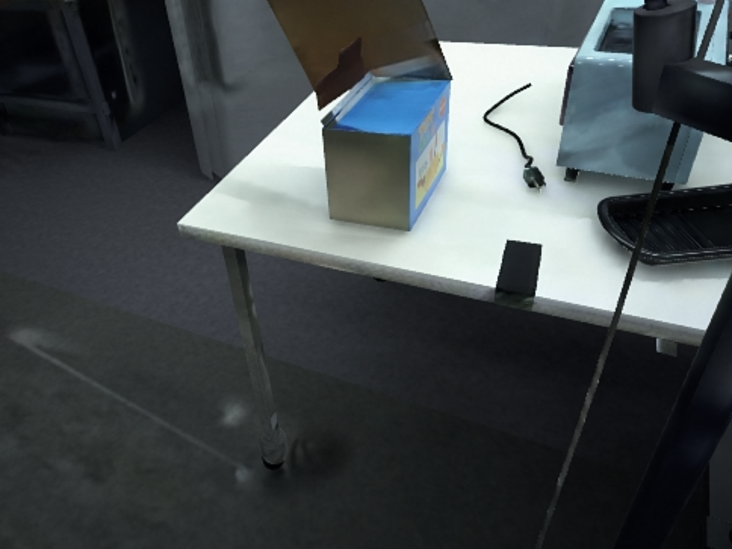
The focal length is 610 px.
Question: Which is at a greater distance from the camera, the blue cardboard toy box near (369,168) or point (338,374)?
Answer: Point (338,374)

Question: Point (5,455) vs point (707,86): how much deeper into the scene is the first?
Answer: 1238 millimeters

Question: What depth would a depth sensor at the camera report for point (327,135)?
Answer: 869 millimeters

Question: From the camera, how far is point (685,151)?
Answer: 923 millimeters

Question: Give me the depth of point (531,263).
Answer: 863 millimeters

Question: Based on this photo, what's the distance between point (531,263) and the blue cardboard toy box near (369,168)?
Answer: 260 millimeters

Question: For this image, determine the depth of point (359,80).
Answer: 955 millimeters

